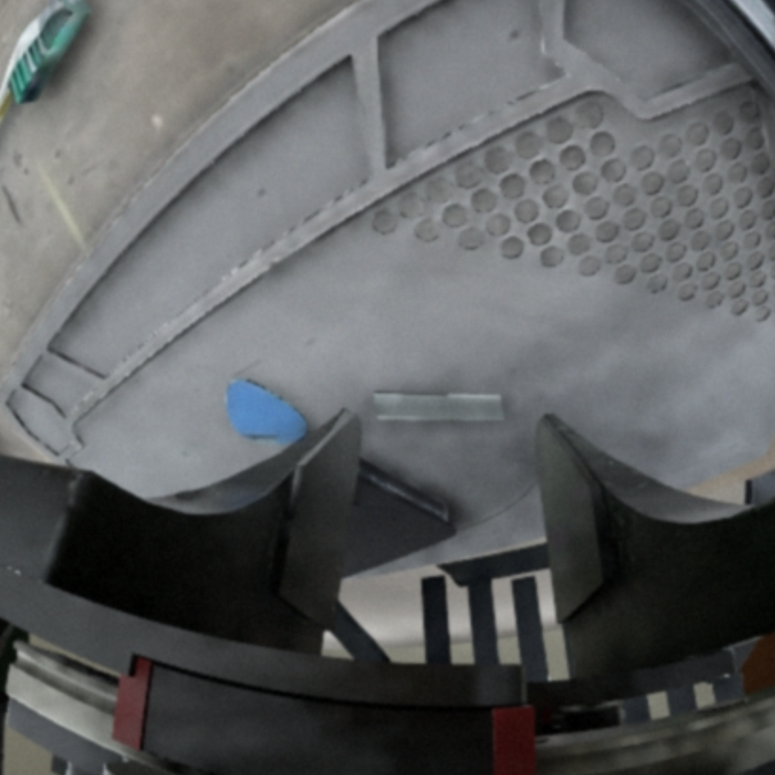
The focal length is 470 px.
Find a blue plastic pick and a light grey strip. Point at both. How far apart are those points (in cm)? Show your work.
Blue plastic pick: pixel (246, 403), depth: about 15.3 cm
Light grey strip: pixel (384, 409), depth: about 15.2 cm
Difference in the image plane: about 5.0 cm
Depth difference = 15.3 - 15.2 = 0.1 cm
Distance = sqrt(difference in the image plane^2 + depth difference^2) = sqrt(5.0^2 + 0.1^2) = 5.0 cm
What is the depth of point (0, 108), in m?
0.079
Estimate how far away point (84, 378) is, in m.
0.151
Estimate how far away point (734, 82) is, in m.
0.085
